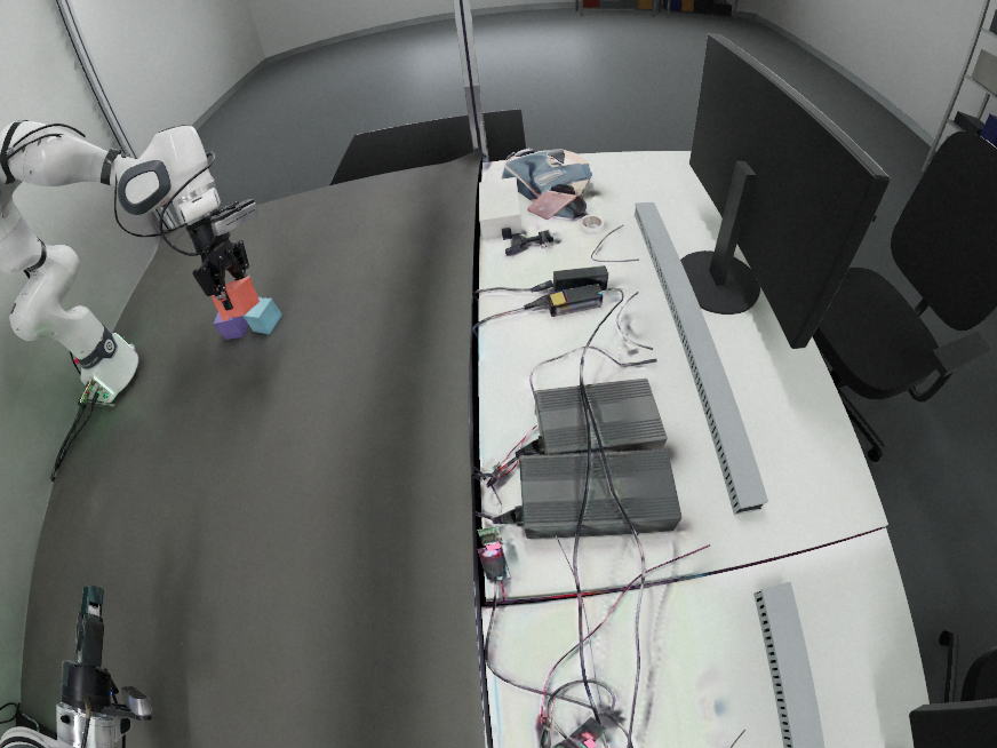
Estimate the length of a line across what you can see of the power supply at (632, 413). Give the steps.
Actual size ≈ 10.8 cm
Edge pixels: (595, 425), (657, 406)
Apparent size = sqrt((657 - 595)^2 + (425 - 406)^2) = 65 px
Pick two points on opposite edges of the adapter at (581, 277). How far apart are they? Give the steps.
Actual size ≈ 11.4 cm
Edge pixels: (553, 279), (608, 277)
Apparent size = sqrt((608 - 553)^2 + (279 - 277)^2) = 55 px
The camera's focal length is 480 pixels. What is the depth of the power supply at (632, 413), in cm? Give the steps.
Distance = focal length * actual size / apparent size = 480 * 10.8 / 65 = 79.8 cm
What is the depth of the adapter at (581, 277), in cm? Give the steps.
Distance = focal length * actual size / apparent size = 480 * 11.4 / 55 = 99.5 cm
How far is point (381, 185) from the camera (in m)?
1.286
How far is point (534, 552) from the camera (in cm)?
70.3
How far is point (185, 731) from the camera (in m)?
0.486
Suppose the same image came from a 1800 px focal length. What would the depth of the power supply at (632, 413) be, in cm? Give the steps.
Distance = focal length * actual size / apparent size = 1800 * 10.8 / 65 = 299.1 cm
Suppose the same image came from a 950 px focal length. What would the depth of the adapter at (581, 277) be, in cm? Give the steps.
Distance = focal length * actual size / apparent size = 950 * 11.4 / 55 = 196.9 cm
